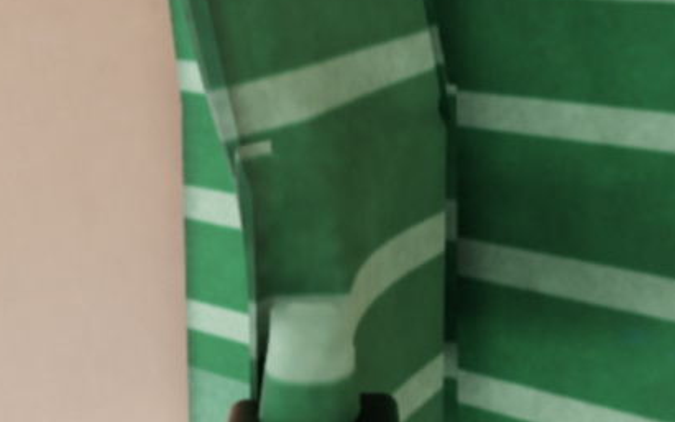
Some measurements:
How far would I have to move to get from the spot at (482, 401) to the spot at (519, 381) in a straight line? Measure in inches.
about 0.4 in
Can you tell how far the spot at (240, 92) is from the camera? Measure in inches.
about 6.6 in
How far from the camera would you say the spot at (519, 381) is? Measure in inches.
about 9.7 in
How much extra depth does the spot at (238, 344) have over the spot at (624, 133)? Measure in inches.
about 2.4 in
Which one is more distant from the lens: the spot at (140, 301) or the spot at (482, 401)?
the spot at (140, 301)
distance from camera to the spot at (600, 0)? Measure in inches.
about 8.9 in
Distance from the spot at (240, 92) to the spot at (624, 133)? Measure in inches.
about 3.5 in
